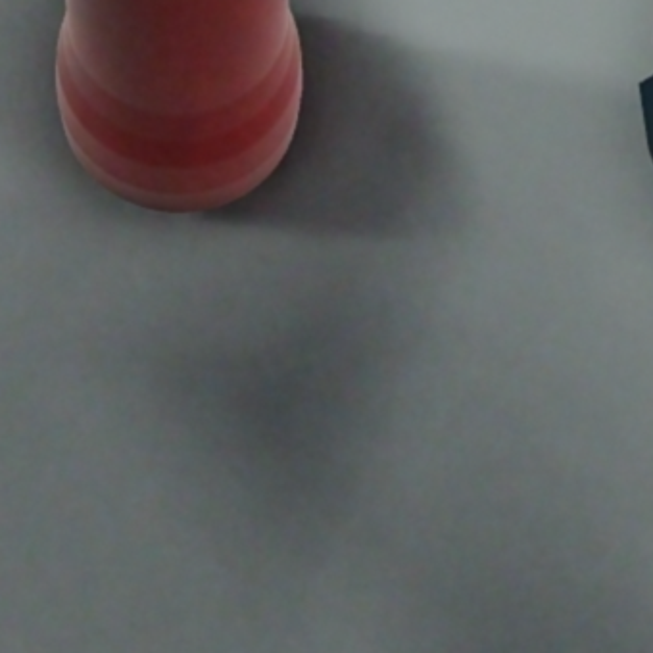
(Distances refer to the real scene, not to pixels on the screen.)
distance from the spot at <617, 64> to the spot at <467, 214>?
0.5 inches
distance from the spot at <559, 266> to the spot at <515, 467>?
0.5 inches
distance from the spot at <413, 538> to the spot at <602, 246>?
0.8 inches
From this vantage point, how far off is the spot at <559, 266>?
4.1 inches
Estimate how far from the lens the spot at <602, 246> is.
4.1 inches
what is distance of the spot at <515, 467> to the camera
3.9 inches
